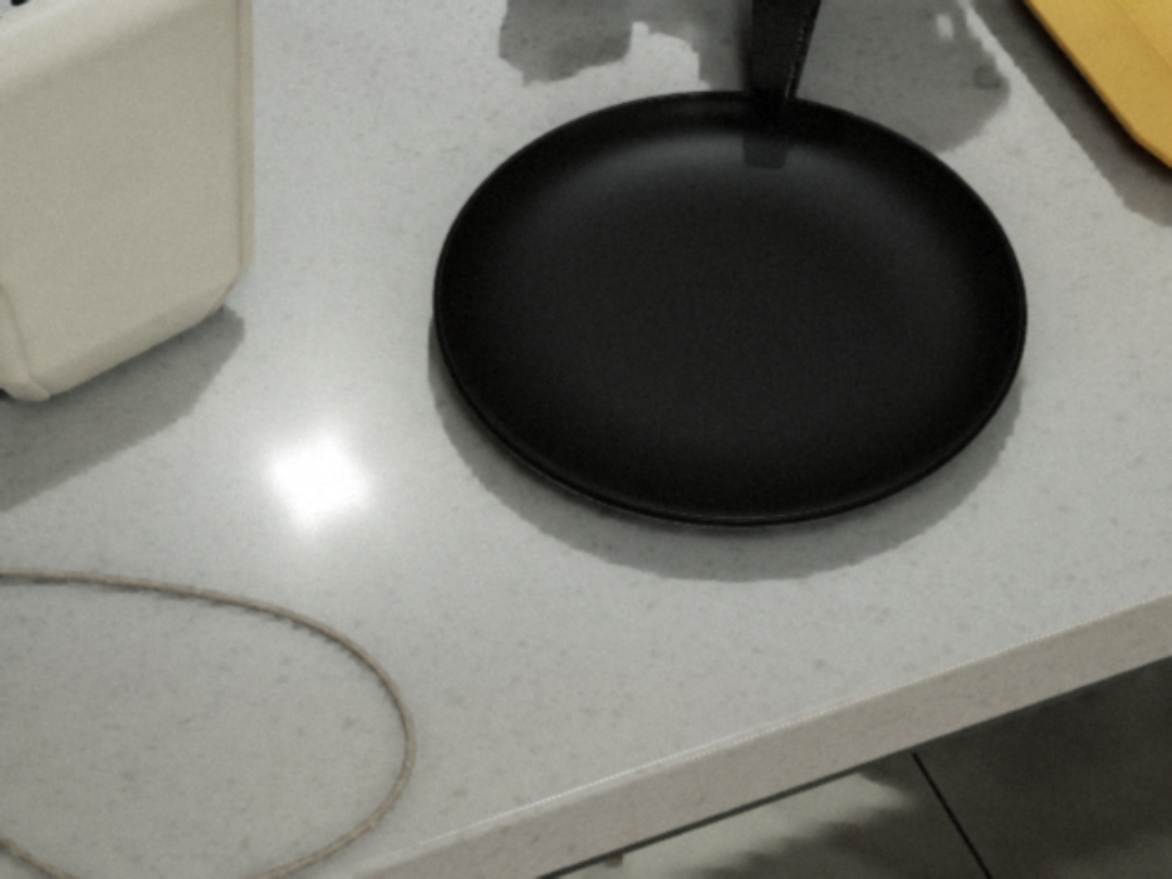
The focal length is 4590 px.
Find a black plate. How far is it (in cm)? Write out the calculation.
Location: (889, 314)
Opposite edges: (432, 309), (1027, 309)
Apparent size = 1027 - 432 = 595 px
Real size ≈ 20.3 cm
Depth = focal length × real size / apparent size = 4590 × 20.3 / 595 = 156.6 cm
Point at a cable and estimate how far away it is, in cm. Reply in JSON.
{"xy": [217, 597], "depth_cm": 149.3}
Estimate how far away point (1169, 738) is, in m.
2.54
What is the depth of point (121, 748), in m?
1.46
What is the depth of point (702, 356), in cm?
156.0
